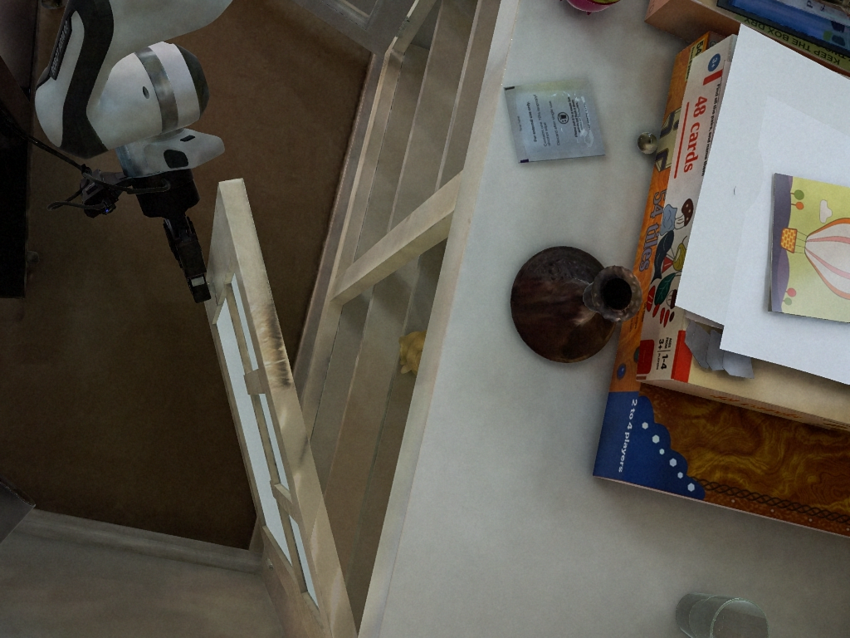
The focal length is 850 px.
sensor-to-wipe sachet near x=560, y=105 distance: 71 cm
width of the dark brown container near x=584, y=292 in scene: 9 cm
